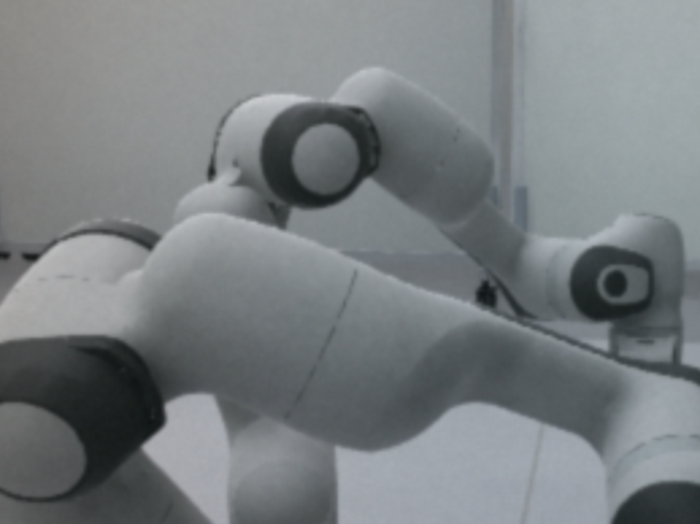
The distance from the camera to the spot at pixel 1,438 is 861 millimeters.
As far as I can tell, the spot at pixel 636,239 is 1688 millimeters from the camera.
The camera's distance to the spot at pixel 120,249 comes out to 972 millimeters.
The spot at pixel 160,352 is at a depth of 890 millimeters.
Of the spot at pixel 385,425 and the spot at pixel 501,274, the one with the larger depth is the spot at pixel 501,274.
